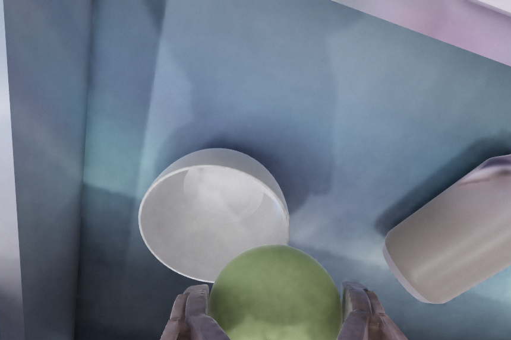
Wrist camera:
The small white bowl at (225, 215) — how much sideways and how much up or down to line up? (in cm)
Jog 3.8 cm left and 1.7 cm up.
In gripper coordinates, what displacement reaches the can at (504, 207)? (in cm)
You'd move 14.8 cm right, 4.5 cm up and 2.7 cm forward.
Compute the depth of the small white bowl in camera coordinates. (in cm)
It's about 29.3 cm away.
